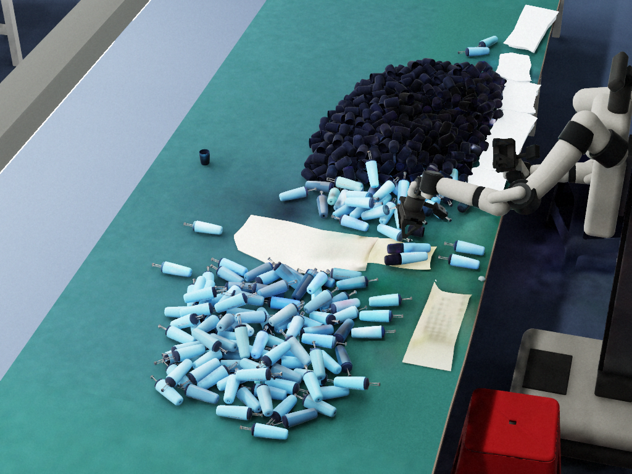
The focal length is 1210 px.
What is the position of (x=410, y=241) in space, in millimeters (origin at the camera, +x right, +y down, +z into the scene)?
(296, 13, 3810)

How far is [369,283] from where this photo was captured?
3.678m

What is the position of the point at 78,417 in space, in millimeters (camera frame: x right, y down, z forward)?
(-637, 483, 3241)

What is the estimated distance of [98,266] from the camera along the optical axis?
147.98 inches

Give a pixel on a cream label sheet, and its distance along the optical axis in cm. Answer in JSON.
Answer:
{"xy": [447, 319], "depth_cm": 353.8}

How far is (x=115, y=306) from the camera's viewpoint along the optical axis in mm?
3606

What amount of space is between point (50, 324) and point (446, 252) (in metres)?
1.233

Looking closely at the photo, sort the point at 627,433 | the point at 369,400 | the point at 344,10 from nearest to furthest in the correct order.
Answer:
the point at 369,400, the point at 627,433, the point at 344,10

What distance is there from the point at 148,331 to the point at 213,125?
1.135m

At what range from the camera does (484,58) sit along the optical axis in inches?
188.73

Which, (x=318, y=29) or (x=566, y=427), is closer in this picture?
(x=566, y=427)

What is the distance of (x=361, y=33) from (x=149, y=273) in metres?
1.710

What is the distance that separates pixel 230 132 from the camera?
4.376 meters

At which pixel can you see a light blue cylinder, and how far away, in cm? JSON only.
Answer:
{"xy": [177, 268], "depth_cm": 370.1}

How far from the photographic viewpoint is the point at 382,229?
3856 mm

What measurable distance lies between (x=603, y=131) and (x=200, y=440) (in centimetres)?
139.2

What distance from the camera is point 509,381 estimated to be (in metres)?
4.439

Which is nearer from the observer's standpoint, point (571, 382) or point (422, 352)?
point (422, 352)

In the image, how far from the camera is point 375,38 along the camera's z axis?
4936 millimetres
